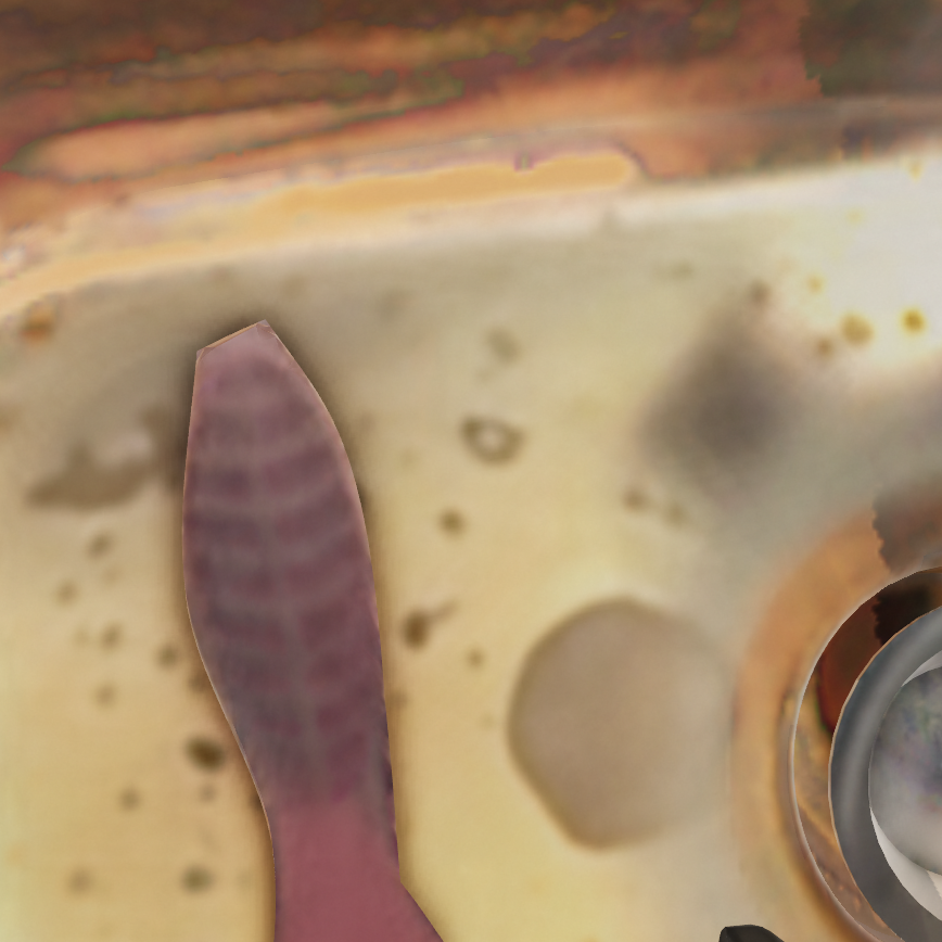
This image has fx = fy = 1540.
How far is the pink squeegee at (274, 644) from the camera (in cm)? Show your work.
Real size ≈ 3.1 cm
Edge pixels: (201, 659), (378, 625)
Size in the image = √((378 - 201)² + (659 - 625)²) = 180 px
Distance from the camera = focal length · real size / size in the image = 1540 · 3.1 / 180 = 26.5 cm
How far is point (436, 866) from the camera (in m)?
0.275
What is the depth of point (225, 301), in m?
0.281
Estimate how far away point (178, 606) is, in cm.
27.6
